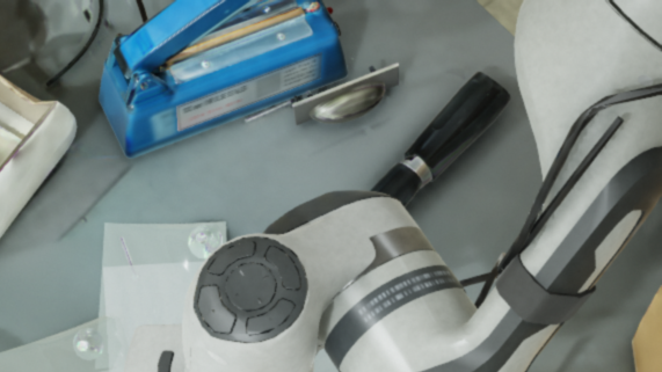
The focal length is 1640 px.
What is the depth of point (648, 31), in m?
0.902
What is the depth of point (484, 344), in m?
0.992
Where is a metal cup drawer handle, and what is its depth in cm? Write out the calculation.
Location: (353, 106)
Edges: (294, 119), (398, 79)
Size in the image = sqrt((398 - 294)^2 + (119 - 79)^2) = 111 px
True size ≈ 10.5 cm
Depth = focal length * true size / size in the image = 1640 * 10.5 / 111 = 155.1 cm
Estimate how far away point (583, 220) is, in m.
0.947
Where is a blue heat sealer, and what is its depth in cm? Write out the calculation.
Location: (171, 95)
Edges: (98, 100), (332, 12)
Size in the image = sqrt((332 - 98)^2 + (100 - 12)^2) = 250 px
True size ≈ 22.1 cm
Depth = focal length * true size / size in the image = 1640 * 22.1 / 250 = 145.0 cm
